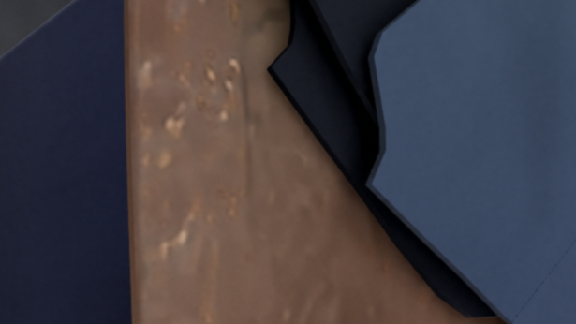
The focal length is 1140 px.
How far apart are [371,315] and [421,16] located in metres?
0.083

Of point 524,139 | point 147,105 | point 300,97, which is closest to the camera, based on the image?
point 147,105

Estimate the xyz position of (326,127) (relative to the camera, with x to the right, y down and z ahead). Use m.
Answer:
(0.010, -0.009, 0.306)

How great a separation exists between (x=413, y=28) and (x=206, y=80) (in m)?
0.061

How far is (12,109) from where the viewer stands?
3.323ft

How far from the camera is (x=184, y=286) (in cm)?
27.3

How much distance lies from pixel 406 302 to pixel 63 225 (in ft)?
2.068

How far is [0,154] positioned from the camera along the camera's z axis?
1.027m

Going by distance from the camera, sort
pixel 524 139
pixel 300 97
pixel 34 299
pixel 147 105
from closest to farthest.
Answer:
pixel 147 105 → pixel 300 97 → pixel 524 139 → pixel 34 299

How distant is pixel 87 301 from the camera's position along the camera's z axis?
2.823 ft

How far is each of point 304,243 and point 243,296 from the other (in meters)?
0.024

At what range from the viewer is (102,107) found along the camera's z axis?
867mm

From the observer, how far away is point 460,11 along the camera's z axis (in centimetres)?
32.3

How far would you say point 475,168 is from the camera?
32.1cm

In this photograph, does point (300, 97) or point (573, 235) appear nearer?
point (300, 97)

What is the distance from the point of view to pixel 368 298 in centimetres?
30.6

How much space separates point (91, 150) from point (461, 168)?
0.594m

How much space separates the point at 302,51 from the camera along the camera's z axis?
0.308 meters

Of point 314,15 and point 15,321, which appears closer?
point 314,15

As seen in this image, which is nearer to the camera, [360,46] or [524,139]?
[360,46]

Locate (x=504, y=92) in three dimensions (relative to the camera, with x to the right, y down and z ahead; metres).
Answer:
(0.063, -0.020, 0.332)

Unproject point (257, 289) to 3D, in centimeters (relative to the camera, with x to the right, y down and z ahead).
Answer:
(-0.8, 3.2, 28.5)

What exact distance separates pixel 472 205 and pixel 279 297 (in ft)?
0.214
